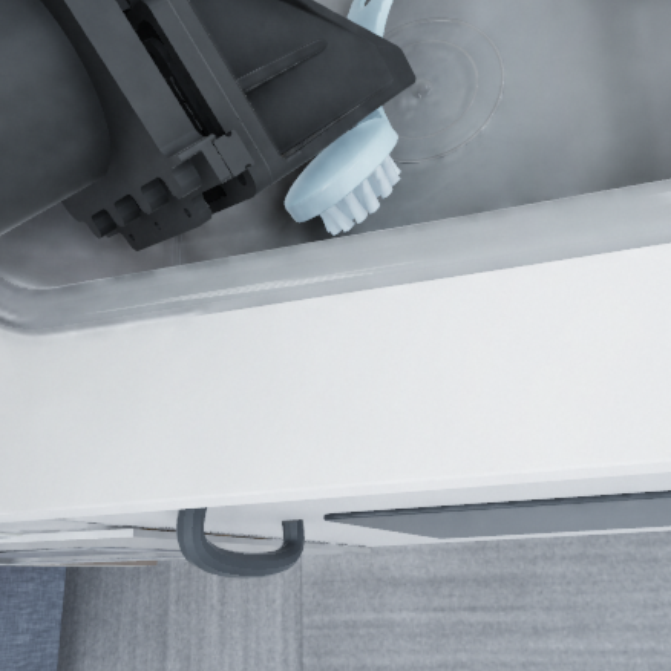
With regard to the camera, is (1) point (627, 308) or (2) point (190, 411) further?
(2) point (190, 411)

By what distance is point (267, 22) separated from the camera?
210 millimetres

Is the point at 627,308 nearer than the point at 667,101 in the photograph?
Yes

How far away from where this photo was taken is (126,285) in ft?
0.653

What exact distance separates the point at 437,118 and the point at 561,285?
0.379 ft

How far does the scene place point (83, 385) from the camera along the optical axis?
0.202 m

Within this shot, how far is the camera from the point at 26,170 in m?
0.172

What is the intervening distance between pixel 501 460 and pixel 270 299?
66 millimetres

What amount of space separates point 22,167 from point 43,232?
0.075m

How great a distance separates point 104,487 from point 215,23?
4.73 inches

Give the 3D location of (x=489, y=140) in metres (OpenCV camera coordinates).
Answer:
(0.051, -0.064, 0.251)

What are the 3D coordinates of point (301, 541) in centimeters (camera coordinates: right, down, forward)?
(-1.4, 8.5, 32.7)

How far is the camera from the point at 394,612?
788 mm

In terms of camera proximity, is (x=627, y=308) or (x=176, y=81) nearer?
(x=627, y=308)

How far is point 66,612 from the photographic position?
36.32 inches

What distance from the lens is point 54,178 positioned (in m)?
0.179

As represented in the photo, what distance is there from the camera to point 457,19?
267mm
